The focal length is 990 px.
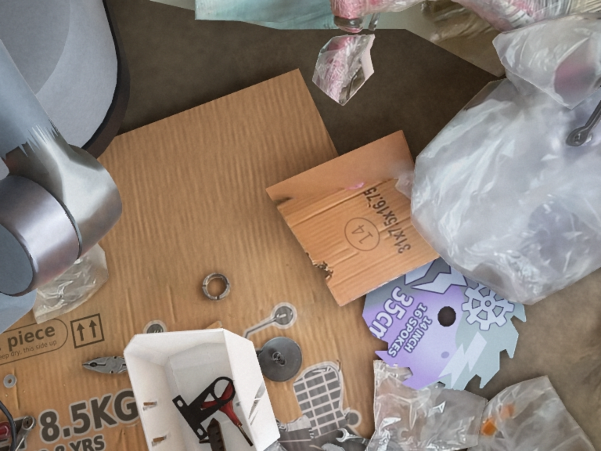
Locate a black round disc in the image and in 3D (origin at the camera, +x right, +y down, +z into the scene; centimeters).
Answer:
(278, 353), at (-3.0, 17.0, 132.1)

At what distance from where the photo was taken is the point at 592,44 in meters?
1.195

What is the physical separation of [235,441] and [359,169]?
0.396 meters

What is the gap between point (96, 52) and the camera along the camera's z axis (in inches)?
50.72

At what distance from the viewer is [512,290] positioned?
1.276 metres

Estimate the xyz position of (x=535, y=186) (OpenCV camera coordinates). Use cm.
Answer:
(29.7, -4.9, 125.4)

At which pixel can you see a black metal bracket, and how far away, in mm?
(190,412), 1291 mm

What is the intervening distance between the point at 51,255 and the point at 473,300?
0.669 meters

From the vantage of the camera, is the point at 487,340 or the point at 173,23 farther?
the point at 173,23

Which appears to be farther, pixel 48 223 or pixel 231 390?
pixel 231 390

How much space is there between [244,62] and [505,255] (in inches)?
19.32

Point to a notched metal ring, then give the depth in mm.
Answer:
[210,276], 1365 mm

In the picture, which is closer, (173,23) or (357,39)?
(357,39)

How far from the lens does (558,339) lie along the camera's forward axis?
50.91 inches

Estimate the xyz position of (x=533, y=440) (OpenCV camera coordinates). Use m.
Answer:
(0.290, 0.268, 1.239)

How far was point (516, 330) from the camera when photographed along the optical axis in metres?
1.305

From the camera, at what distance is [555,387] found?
127.8 cm

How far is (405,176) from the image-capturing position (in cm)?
134.0

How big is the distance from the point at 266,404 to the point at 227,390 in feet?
0.183

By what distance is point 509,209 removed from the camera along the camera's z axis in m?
1.262
